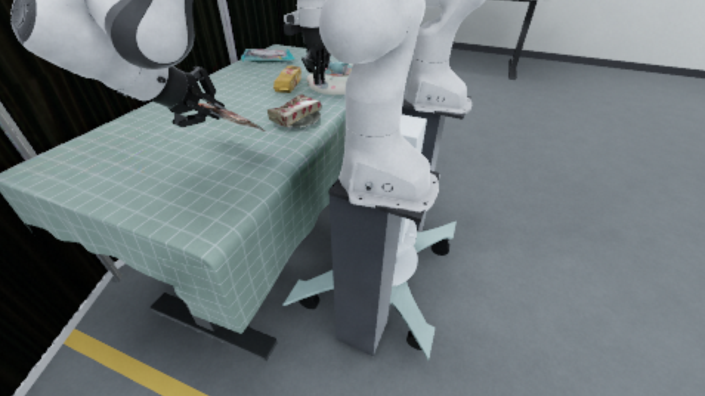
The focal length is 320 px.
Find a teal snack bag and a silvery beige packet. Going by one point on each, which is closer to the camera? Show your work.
Teal snack bag: at (262, 58), depth: about 134.3 cm
Silvery beige packet: at (305, 108), depth: about 92.5 cm
Comparison: 92.5 < 134.3
Answer: silvery beige packet
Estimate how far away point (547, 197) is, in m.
1.78
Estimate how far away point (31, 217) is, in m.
0.75
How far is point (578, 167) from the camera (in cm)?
201.5
